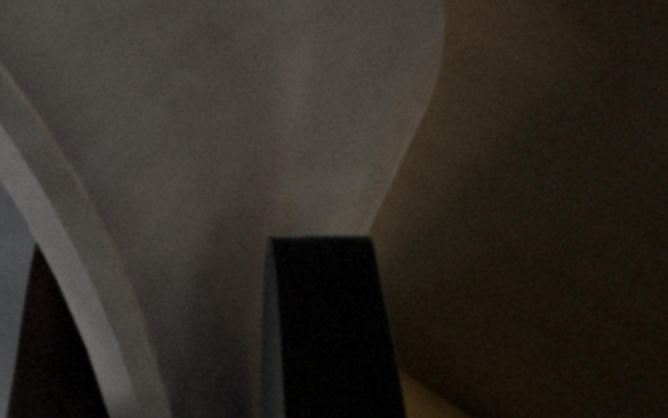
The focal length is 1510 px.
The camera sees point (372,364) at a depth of 87 millimetres.
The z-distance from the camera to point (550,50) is 214 millimetres.
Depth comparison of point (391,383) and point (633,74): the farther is point (633,74).
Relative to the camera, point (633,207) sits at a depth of 210 millimetres.
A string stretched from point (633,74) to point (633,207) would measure 19 millimetres.
